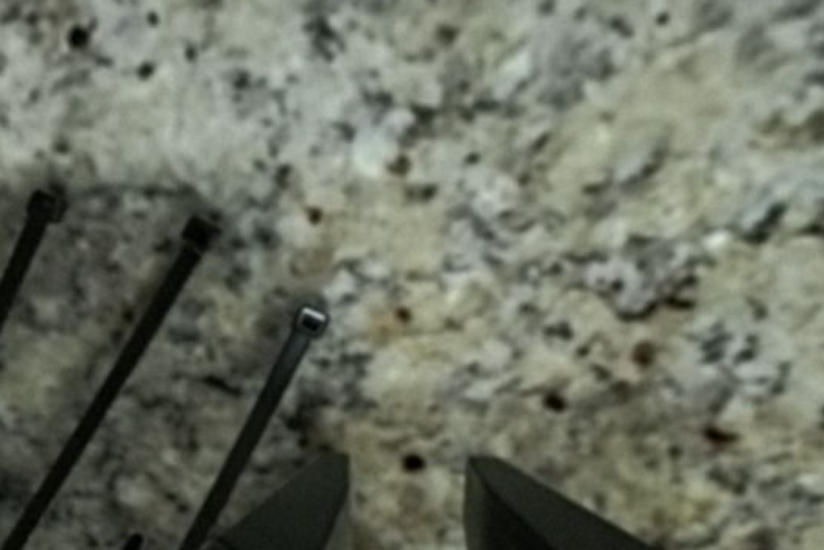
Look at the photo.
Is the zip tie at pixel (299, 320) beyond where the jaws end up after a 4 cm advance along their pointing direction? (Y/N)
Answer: Y
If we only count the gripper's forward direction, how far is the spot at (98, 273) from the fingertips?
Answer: Estimated 6.9 cm.
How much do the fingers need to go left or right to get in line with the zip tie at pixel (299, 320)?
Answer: Maybe 1.8 cm to the left.
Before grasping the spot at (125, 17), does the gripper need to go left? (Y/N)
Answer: Y
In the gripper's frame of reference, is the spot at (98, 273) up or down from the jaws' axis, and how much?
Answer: Go 1.5 cm up.
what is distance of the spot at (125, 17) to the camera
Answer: Depth: 15.8 cm.
